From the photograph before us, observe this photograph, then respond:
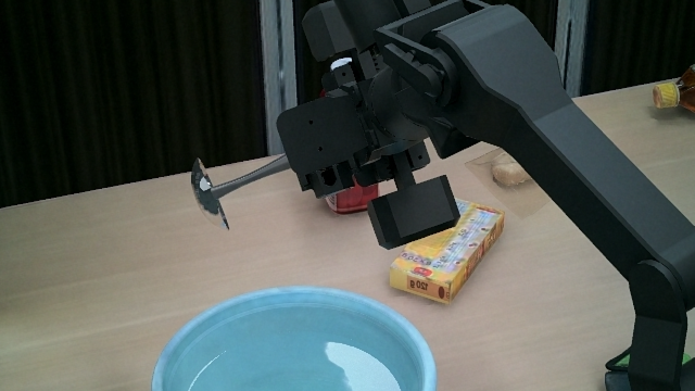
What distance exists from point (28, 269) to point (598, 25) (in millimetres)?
1203

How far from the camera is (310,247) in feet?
5.087

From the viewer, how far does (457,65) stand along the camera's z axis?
817mm

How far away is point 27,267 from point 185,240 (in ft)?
0.589

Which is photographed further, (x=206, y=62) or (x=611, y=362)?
(x=206, y=62)

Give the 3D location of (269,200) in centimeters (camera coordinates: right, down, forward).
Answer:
(-9.3, 0.6, 162.9)

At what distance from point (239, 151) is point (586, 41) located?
667 mm

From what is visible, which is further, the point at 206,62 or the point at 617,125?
the point at 206,62

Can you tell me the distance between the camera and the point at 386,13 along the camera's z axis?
88.1 centimetres

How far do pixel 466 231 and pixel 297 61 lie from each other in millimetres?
660

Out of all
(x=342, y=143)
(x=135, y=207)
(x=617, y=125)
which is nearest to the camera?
(x=342, y=143)

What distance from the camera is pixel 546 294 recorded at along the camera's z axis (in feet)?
4.824

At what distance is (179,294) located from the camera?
1.484m

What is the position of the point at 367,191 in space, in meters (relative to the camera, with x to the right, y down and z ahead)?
(0.023, -0.004, 1.583)

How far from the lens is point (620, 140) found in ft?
5.645

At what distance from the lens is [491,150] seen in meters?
1.709

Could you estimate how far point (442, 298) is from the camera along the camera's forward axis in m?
1.458

